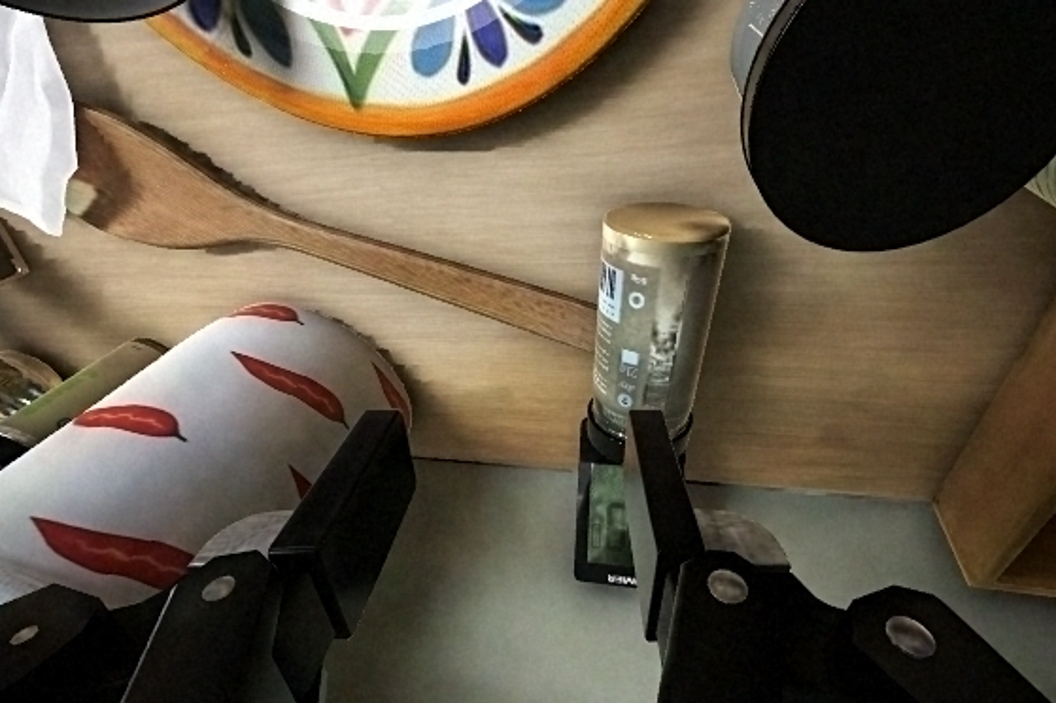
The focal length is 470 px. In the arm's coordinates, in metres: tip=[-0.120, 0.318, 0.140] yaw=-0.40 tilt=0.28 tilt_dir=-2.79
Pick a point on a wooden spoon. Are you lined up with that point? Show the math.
Wooden spoon: at (112, 174)
Spot straight below the gripper: (606, 212)
Offset right in the picture: about -0.243 m
Offset up in the picture: about 0.004 m
Picture right, in the arm's axes = (cos(yaw), sin(yaw)) = (cos(-0.40), sin(-0.40)) = (0.921, -0.389)
Picture up, in the arm's axes = (-sin(yaw), cos(yaw)) = (0.389, 0.921)
Move = offset right * picture right + offset up * picture up = -0.243 * (0.921, -0.389) + 0.004 * (0.389, 0.921) = (-0.222, 0.098) m
Target = tip + move = (-0.120, 0.318) + (-0.222, 0.098) = (-0.342, 0.416) m
Distance to move = sqrt((-0.222)^2 + 0.098^2) = 0.243 m
Lined up (within 0.02 m)? 0.243 >= 0.02, so no
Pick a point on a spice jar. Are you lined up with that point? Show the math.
Spice jar: at (645, 344)
Spot straight below the gripper: (606, 212)
Offset right in the picture: about 0.024 m
Offset up in the picture: about -0.031 m
Picture right, in the arm's axes = (cos(yaw), sin(yaw)) = (cos(-0.40), sin(-0.40)) = (0.921, -0.389)
Picture up, in the arm's axes = (-sin(yaw), cos(yaw)) = (0.389, 0.921)
Move = offset right * picture right + offset up * picture up = 0.024 * (0.921, -0.389) + (-0.031) * (0.389, 0.921) = (0.010, -0.038) m
Target = tip + move = (-0.120, 0.318) + (0.010, -0.038) = (-0.110, 0.280) m
Distance to move = sqrt(0.010^2 + (-0.038)^2) = 0.039 m
Lined up (within 0.02 m)? 0.039 >= 0.02, so no
